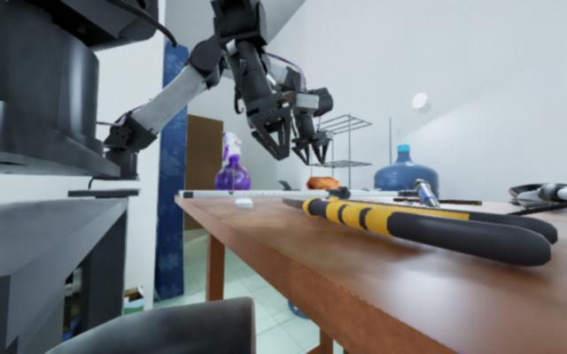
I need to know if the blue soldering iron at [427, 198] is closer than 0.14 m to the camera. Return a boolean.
false
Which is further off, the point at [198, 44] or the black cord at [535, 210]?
point at [198, 44]
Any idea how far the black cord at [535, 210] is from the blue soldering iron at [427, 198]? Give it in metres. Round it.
0.11
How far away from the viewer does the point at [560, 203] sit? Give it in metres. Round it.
0.14
